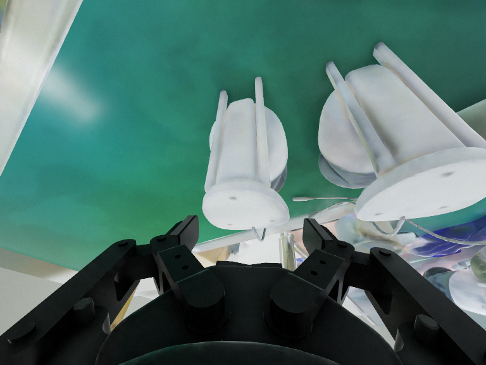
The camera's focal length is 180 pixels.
sensor-to-spot at (x=219, y=135) distance - 0.168m
the spot at (x=296, y=61) from gripper fingertips - 0.176m
left-right and up-down from the gripper's centerline to the spot at (x=80, y=43) - left 0.188m, up 0.177m
gripper advance to level with the spot at (x=80, y=43) - 0.068m
wrist image vertical delta from the gripper axis to the spot at (x=219, y=135) - up 0.076m
